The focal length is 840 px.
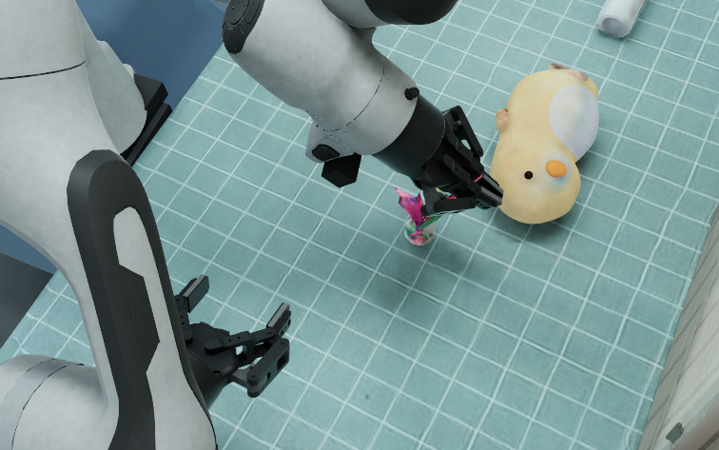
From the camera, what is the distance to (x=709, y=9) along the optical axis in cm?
113.7

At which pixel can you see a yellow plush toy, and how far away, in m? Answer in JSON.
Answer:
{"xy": [548, 129], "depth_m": 0.972}

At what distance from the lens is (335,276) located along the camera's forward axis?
100.6 centimetres

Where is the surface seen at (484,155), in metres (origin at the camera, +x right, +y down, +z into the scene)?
(0.160, -0.089, 1.064)

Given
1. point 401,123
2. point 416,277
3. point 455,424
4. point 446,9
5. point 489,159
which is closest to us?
point 446,9

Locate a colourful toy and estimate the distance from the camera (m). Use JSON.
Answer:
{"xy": [424, 235], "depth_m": 0.981}

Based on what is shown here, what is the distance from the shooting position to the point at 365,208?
1045 millimetres

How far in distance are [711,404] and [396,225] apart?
0.474m

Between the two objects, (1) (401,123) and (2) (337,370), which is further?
(2) (337,370)

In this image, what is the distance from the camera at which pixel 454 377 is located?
93.1 centimetres

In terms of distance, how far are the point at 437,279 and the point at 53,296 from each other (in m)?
0.469

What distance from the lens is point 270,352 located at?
2.546 feet

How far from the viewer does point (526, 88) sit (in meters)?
1.008

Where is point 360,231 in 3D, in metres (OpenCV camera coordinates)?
(0.002, 0.008, 1.031)

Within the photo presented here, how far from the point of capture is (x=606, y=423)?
88.9 cm

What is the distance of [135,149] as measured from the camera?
1128 mm

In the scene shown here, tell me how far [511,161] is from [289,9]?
37.7 centimetres

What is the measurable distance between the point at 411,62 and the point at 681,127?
0.364 meters

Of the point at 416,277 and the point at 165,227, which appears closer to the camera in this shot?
the point at 416,277
